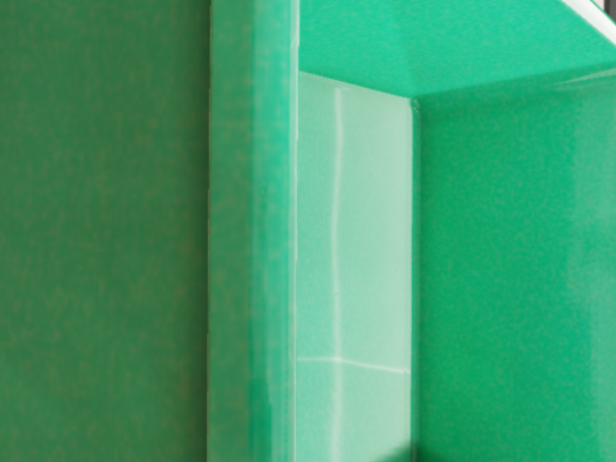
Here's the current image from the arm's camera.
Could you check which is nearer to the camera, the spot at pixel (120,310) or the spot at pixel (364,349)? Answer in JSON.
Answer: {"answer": "spot at pixel (120,310)"}
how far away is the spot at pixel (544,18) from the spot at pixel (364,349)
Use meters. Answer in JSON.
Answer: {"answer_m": 0.199}
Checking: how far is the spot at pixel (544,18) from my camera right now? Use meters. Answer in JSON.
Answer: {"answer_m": 0.391}
